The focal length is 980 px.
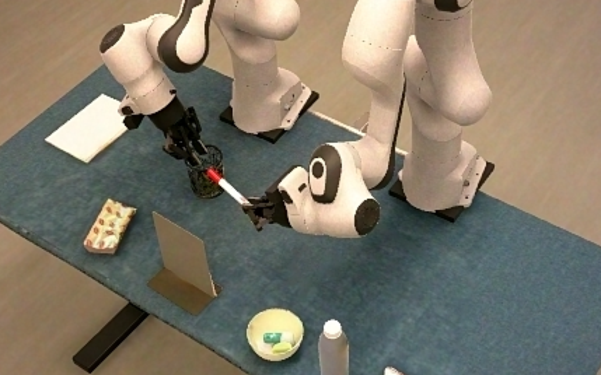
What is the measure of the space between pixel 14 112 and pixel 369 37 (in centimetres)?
233.6

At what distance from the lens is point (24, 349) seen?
2937 millimetres

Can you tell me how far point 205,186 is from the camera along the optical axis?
2.275 m

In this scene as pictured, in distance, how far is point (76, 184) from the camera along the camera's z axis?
236.2cm

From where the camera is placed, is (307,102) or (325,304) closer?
(325,304)

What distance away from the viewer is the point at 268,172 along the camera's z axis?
235.6 cm

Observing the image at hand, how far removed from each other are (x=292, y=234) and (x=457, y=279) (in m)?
0.385

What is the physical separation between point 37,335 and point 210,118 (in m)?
0.968

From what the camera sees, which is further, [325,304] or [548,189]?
[548,189]

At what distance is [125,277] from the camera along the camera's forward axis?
215.2cm

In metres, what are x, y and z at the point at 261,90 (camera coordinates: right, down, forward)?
(-0.095, -0.235, 2.355)

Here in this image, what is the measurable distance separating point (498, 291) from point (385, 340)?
0.271 metres

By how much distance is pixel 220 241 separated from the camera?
2212mm

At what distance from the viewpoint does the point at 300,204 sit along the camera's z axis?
1.868 meters

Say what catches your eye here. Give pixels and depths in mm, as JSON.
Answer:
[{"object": "white notepad", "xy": [101, 130], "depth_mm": 2478}, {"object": "patterned wrapped package", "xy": [111, 234], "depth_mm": 2200}, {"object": "metal stand", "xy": [184, 274], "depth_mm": 2123}, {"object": "cream bowl", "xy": [286, 322], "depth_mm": 2017}, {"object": "water bottle", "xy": [338, 353], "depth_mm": 1820}]

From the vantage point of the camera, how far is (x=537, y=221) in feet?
7.233

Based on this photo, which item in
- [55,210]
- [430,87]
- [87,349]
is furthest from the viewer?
[87,349]

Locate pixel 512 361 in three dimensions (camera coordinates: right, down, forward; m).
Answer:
(0.422, 0.348, 1.952)
